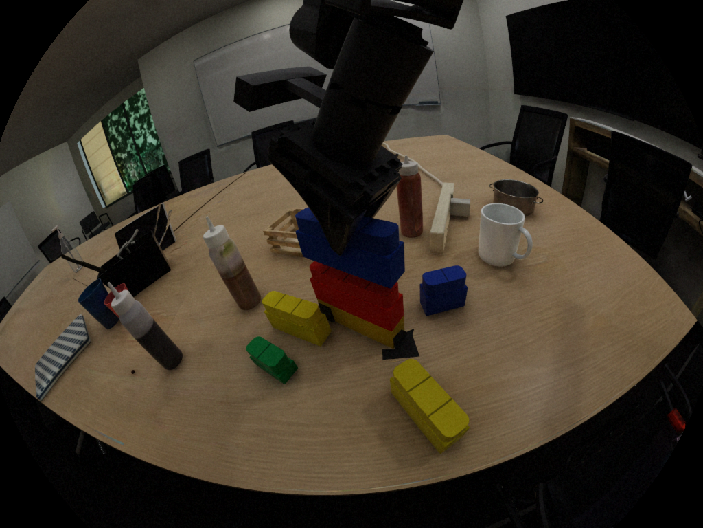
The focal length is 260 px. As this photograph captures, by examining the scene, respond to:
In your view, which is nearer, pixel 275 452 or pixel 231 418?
pixel 275 452

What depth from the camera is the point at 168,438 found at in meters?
0.24

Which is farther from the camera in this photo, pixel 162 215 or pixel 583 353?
pixel 162 215

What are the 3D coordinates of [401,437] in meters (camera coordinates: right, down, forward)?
(0.053, 0.184, 0.226)

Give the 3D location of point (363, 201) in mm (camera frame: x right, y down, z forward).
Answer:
(10, -50, 201)

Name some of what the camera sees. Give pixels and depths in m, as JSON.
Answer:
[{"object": "yellow building block", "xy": [450, 420], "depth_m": 0.183}, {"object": "short blue building block", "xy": [439, 296], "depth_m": 0.333}, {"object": "black utensil holder", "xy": [143, 258], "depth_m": 0.542}, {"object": "white mug", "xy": [503, 235], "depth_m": 0.361}, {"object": "chair", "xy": [626, 200], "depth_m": 0.737}]

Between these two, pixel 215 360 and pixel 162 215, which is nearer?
pixel 215 360

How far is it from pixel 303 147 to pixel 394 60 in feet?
0.31

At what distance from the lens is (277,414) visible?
268 millimetres

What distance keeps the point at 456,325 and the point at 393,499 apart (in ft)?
2.56

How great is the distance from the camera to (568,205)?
1.718 feet

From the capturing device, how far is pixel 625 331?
0.728 ft

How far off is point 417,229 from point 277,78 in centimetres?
39.8

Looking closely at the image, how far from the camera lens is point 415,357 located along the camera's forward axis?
0.997 feet

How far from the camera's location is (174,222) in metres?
0.98

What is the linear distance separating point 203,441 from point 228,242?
0.29m

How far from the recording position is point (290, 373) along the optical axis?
1.008 feet

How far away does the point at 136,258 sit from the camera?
0.53m
